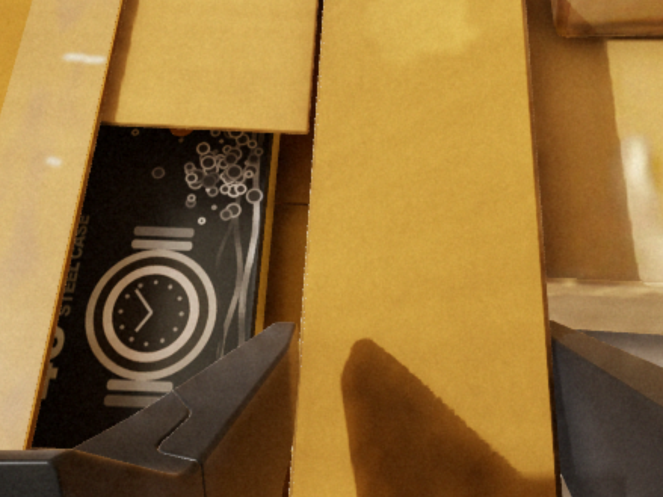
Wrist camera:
**What's the distance to the point at 609,257 from the camera position? (Unit: centimeters)**
about 12.2 cm

**Work out whether the point at 107,46 or the point at 399,127 is the more distant one.**
the point at 107,46

**Which is further off, the point at 151,129 or the point at 269,89?**
the point at 151,129

